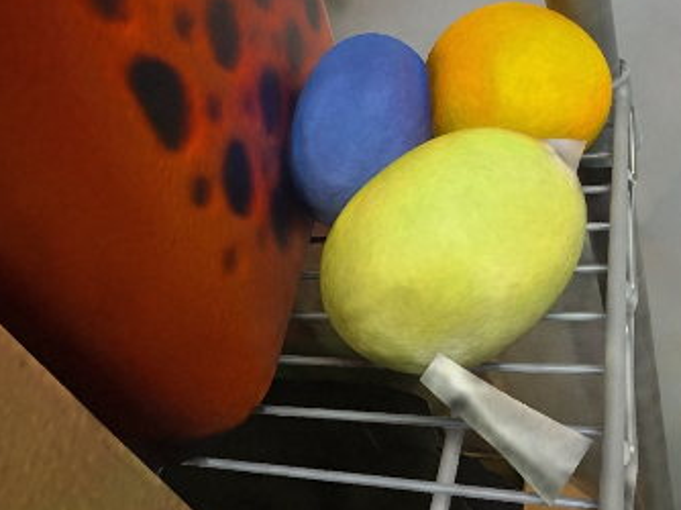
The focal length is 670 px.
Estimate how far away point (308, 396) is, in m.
0.62
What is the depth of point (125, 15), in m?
0.14
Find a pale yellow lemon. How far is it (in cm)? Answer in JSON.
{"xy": [437, 272], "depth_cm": 17.4}
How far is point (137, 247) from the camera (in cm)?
15.6
